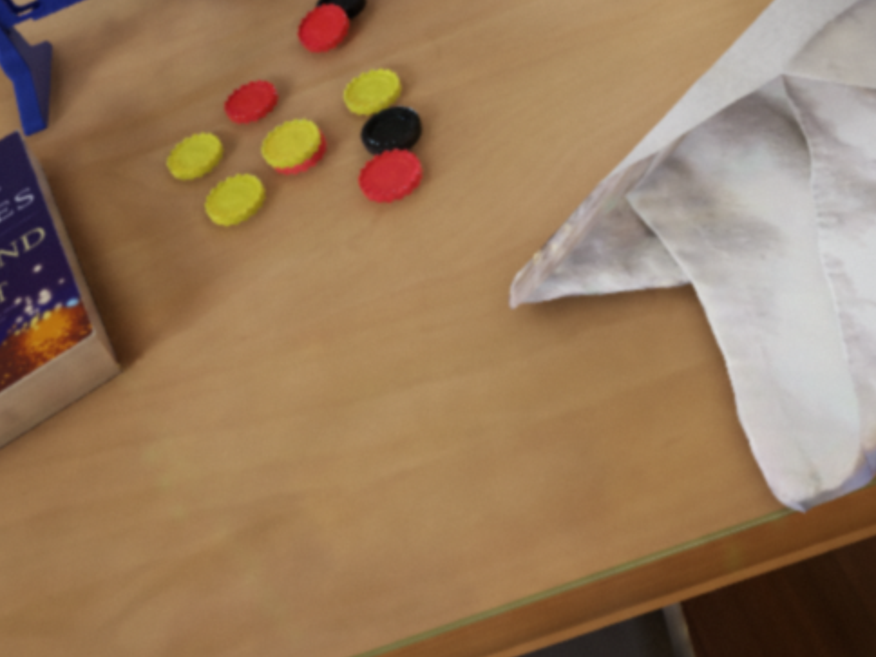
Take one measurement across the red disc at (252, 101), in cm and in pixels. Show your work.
Actual span ≈ 3.1 cm
Edge pixels: (226, 112), (276, 92)
Apparent span = √((276 − 226)² + (112 − 92)²) = 54 px
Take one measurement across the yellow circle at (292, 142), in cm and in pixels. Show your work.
Actual span ≈ 3.1 cm
Edge pixels: (266, 159), (317, 128)
Apparent span = √((317 − 266)² + (159 − 128)²) = 60 px
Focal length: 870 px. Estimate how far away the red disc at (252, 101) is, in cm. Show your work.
Depth = focal length × actual span ÷ apparent span = 870 × 3.1 ÷ 54 = 49.9 cm
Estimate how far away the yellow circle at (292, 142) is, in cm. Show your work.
Depth = focal length × actual span ÷ apparent span = 870 × 3.1 ÷ 60 = 45.0 cm
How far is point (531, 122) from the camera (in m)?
0.423
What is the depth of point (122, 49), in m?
0.584
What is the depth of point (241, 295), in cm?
40.6
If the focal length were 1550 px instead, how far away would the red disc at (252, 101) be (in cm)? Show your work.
Depth = focal length × actual span ÷ apparent span = 1550 × 3.1 ÷ 54 = 89.0 cm
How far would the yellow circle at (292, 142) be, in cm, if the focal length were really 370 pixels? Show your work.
Depth = focal length × actual span ÷ apparent span = 370 × 3.1 ÷ 60 = 19.1 cm
